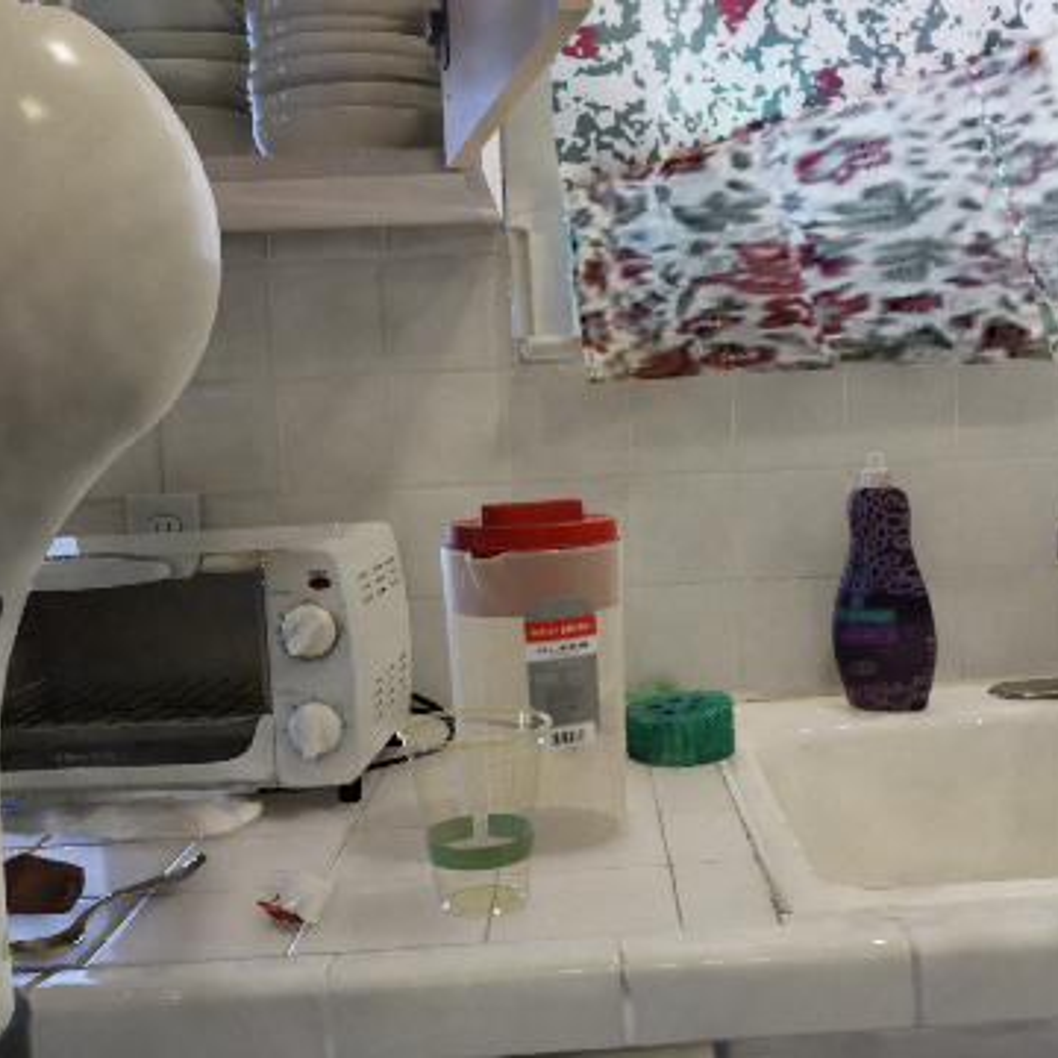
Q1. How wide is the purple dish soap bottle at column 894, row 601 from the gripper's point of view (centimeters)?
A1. 9.0

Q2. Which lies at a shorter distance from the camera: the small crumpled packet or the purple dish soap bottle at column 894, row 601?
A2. small crumpled packet

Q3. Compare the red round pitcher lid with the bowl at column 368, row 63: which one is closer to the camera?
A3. red round pitcher lid

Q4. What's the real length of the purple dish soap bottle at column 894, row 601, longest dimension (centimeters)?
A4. 21.2

